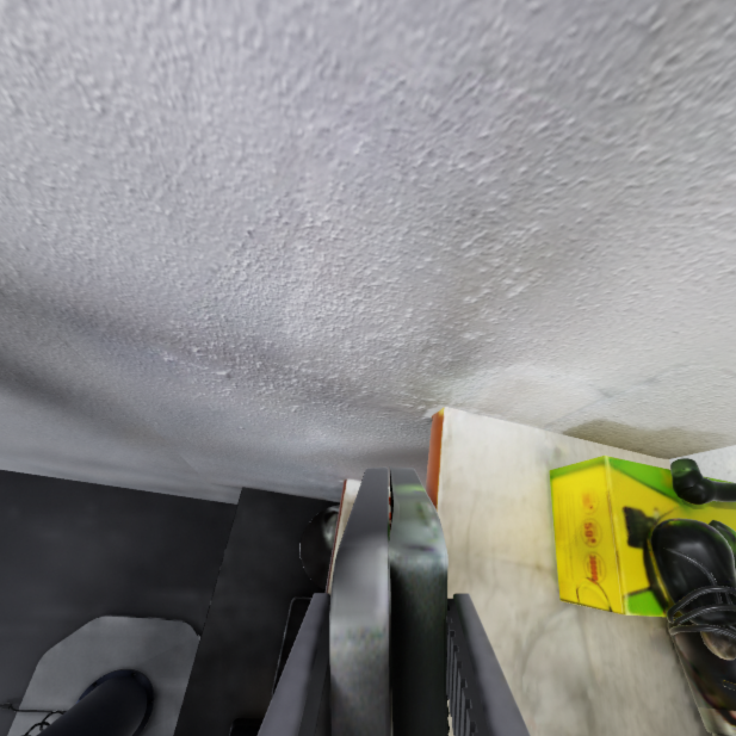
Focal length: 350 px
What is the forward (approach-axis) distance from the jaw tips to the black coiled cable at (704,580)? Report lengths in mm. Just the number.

118

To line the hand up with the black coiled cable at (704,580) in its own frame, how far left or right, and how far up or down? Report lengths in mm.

right: 202, then down: 71

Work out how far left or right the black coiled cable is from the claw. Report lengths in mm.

right: 202

